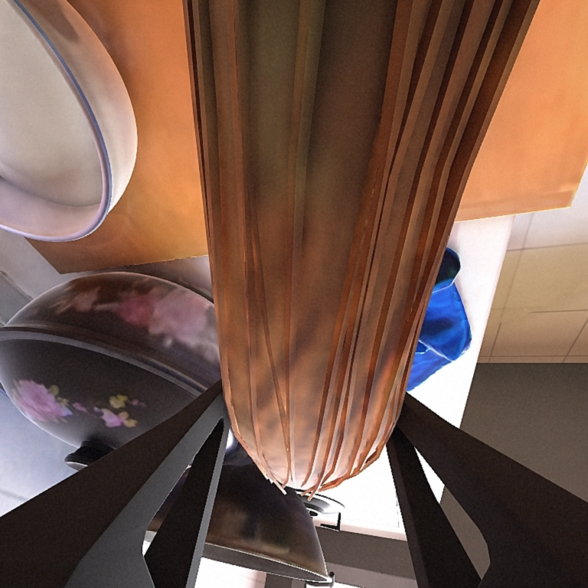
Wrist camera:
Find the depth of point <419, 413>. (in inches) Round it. 3 in.
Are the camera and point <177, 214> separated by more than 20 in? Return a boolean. False
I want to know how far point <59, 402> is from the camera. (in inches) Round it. 9 in.
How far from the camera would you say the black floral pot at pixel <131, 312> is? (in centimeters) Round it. 24 cm.
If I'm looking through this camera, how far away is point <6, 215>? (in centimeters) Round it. 18 cm.
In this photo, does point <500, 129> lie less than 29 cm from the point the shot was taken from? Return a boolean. True
